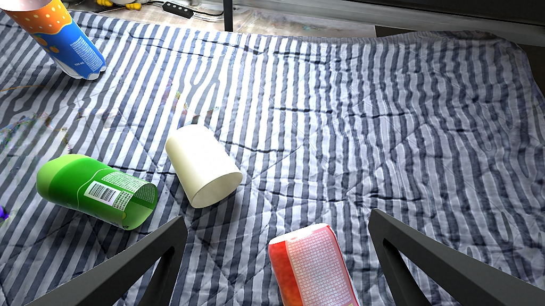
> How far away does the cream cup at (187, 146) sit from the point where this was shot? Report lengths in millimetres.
Approx. 254 mm.
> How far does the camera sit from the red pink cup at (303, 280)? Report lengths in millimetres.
Approx. 194 mm.
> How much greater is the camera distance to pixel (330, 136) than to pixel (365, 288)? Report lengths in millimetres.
Approx. 85 mm.
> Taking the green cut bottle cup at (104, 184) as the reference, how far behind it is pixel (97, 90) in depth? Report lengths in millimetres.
Approx. 122 mm.
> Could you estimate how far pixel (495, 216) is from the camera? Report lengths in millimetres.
Approx. 283 mm.
